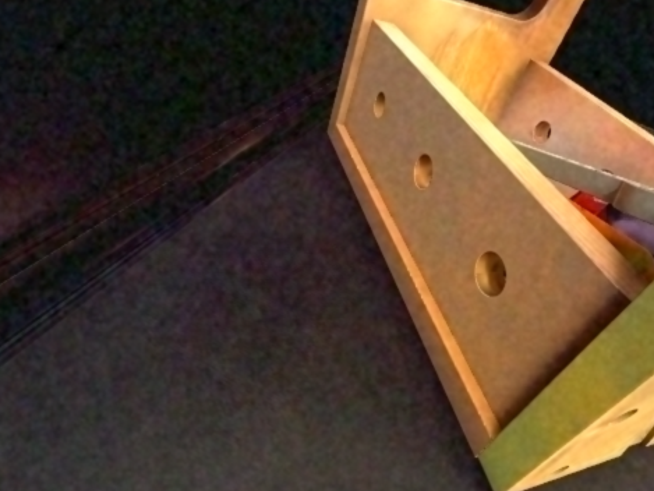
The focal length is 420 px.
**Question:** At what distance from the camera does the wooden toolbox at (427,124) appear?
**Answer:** roughly 0.156 m

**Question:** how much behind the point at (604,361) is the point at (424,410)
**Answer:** roughly 0.052 m

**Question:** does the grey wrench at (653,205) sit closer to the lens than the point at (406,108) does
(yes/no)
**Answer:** yes

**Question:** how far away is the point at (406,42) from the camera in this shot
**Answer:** roughly 0.186 m

